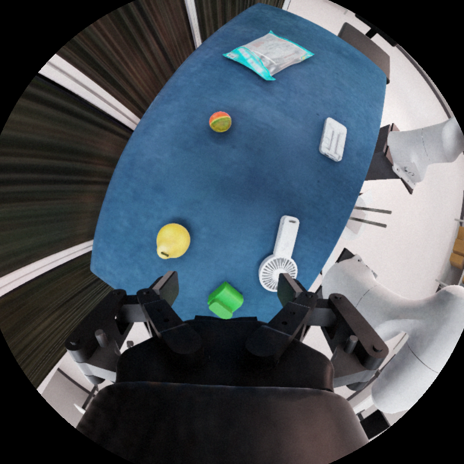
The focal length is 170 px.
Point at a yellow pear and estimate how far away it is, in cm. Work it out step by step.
Pixel: (170, 235)
Edge pixels: (156, 241), (190, 241)
Apparent span = 190 - 156 = 34 px
Physical span ~ 7.0 cm
Distance = focal length * physical span / apparent span = 170 * 7.0 / 34 = 35.0 cm
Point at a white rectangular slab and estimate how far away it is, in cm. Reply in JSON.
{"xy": [336, 132], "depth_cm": 33.1}
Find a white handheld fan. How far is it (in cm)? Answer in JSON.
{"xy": [277, 265], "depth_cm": 39.3}
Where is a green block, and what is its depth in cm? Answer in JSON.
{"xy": [222, 308], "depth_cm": 37.1}
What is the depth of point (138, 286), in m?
0.414
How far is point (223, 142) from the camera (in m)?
0.352
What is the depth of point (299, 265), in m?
0.412
